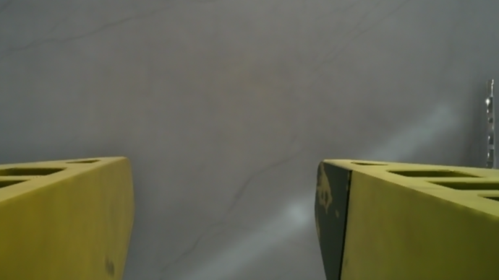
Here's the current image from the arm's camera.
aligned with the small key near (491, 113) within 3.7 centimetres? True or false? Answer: False.
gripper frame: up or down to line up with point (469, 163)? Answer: Move the gripper down.
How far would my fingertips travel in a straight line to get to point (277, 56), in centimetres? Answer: 4.7 centimetres away.
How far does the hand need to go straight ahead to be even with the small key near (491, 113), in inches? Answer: 1.4 inches from the fingertips.
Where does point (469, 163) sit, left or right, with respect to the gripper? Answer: That's right.
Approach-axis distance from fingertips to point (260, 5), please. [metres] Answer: 0.042 metres in the pointing direction.
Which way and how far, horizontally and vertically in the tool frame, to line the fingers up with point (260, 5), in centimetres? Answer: It's 1.0 centimetres to the right and 3.3 centimetres up in the gripper's frame.
